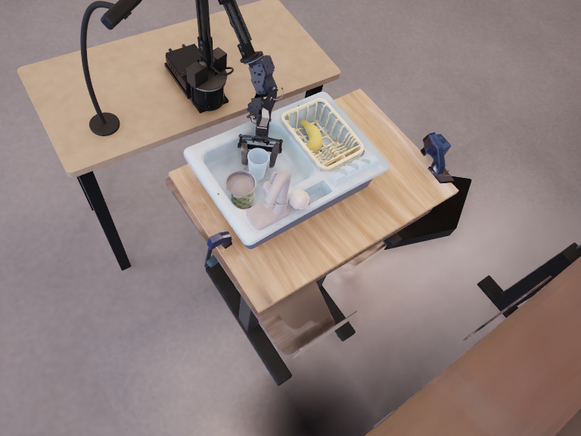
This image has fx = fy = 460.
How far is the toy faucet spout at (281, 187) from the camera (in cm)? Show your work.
Physical span ≈ 7.6 cm
Edge pixels: (271, 208), (289, 171)
Apparent span = √((289 - 271)² + (208 - 171)²) = 41 px
Distance from the camera = focal length · physical span / apparent span = 460 · 7.6 / 41 = 85.3 cm
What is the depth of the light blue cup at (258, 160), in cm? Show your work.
Physical span ≈ 7.5 cm
Edge pixels: (258, 148), (258, 180)
Apparent span = 180 - 148 = 32 px
Distance from the camera = focal length · physical span / apparent span = 460 · 7.5 / 32 = 107.8 cm
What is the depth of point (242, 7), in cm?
144.7
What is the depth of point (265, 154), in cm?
102.6
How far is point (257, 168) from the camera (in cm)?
101.1
